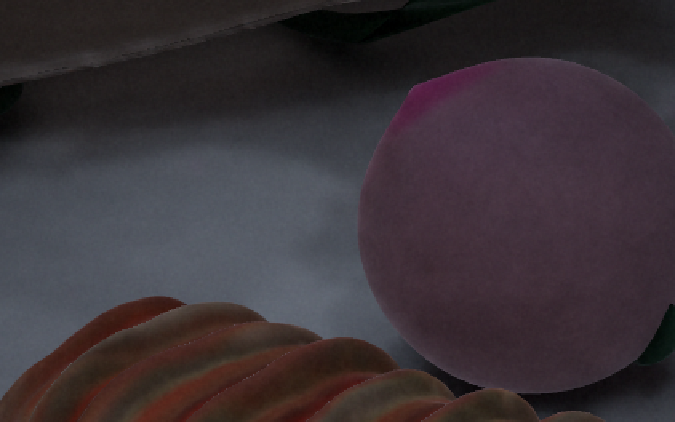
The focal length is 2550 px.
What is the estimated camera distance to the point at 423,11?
0.664m

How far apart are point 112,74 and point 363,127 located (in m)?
0.076

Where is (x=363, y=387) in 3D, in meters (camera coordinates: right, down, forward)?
(0.004, 0.028, 0.399)

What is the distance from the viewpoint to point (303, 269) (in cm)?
54.8

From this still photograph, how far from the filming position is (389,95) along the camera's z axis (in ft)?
2.144

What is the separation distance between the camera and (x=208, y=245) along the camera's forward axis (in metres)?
0.560

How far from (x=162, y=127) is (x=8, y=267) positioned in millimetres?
93

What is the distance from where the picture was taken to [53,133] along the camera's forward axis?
626 millimetres

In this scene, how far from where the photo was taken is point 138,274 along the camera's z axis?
21.47 inches

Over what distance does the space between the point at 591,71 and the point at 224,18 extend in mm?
204

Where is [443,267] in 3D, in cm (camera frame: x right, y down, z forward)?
(1.9, 1.0, 46.5)

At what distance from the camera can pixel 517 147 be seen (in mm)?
464

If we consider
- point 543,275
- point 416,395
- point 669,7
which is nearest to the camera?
point 416,395

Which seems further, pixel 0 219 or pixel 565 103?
pixel 0 219

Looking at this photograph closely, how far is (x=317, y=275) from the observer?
545 millimetres

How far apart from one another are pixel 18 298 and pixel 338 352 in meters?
0.138

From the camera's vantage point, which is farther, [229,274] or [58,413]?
[229,274]
